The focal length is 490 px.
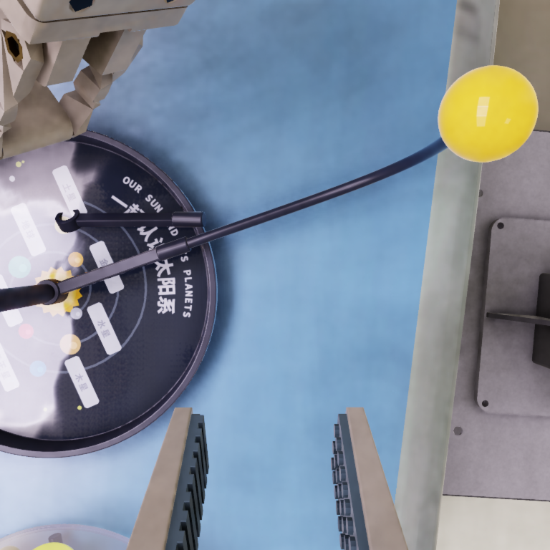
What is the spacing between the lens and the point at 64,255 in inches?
7.73

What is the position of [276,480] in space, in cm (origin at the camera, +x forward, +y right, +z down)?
(20.7, 0.1, 8.6)

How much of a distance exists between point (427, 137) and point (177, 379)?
143mm

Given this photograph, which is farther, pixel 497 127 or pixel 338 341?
pixel 338 341

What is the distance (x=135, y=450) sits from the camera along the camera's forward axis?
0.670 ft

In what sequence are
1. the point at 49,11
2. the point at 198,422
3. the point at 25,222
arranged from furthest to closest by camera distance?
the point at 25,222, the point at 198,422, the point at 49,11

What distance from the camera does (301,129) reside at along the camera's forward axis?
20.2 cm

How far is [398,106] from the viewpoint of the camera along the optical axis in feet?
0.667

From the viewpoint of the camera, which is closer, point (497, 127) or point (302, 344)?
point (497, 127)

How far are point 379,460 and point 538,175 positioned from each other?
25.92 inches

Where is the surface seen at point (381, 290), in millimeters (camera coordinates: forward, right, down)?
(206, 44, 6)

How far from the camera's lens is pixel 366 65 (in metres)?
0.202

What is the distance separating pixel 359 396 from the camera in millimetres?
207

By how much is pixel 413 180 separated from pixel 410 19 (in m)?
0.065

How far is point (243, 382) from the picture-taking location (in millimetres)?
205

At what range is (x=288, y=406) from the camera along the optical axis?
0.675 feet

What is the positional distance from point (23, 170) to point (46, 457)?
11.2cm
